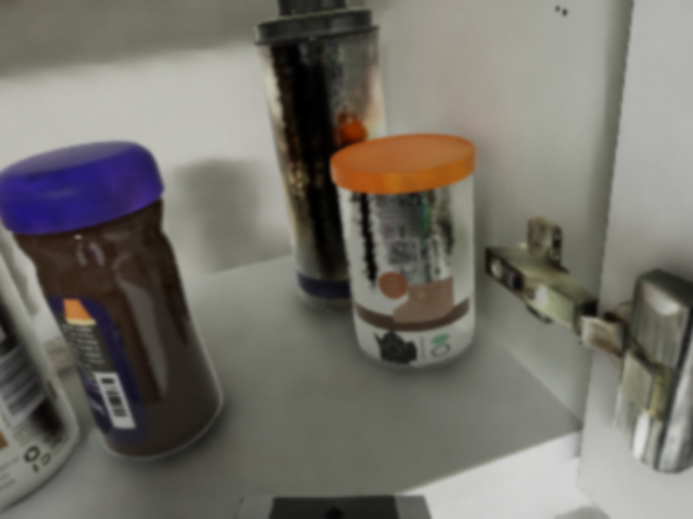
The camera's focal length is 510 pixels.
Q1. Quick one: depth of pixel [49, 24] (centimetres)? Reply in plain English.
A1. I'd estimate 33.4 centimeters.

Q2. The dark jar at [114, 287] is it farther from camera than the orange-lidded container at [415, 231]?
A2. No

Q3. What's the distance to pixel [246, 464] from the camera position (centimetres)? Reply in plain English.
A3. That's 24.3 centimeters.

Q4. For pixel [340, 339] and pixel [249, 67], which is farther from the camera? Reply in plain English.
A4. The more distant is pixel [249, 67].

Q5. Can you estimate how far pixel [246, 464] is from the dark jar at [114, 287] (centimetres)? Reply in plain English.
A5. 10.3 centimeters

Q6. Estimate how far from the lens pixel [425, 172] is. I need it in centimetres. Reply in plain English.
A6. Roughly 23.7 centimeters.

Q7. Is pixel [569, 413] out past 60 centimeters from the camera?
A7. No

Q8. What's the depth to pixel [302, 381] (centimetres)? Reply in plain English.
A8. That's 29.3 centimeters.

